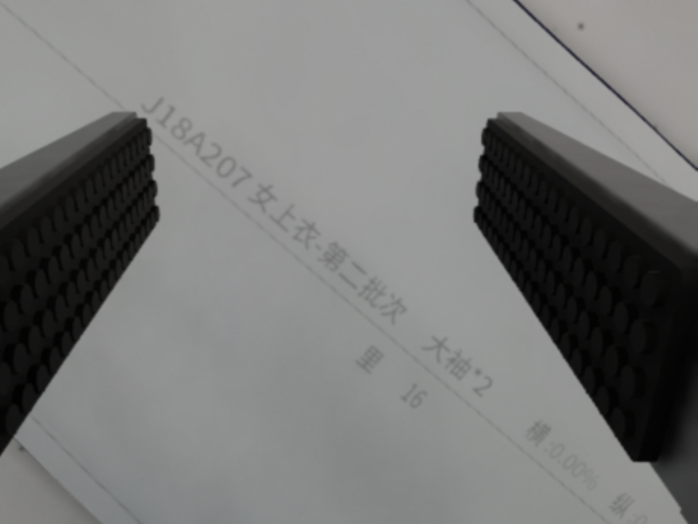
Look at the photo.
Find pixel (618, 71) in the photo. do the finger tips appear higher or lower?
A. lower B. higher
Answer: A
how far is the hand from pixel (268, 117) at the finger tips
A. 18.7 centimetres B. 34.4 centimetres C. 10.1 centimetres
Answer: C
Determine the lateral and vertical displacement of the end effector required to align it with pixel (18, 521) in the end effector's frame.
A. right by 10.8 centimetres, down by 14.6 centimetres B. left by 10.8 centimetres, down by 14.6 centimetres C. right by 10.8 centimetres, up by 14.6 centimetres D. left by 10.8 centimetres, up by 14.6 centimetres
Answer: B
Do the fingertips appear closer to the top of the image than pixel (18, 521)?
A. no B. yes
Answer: B
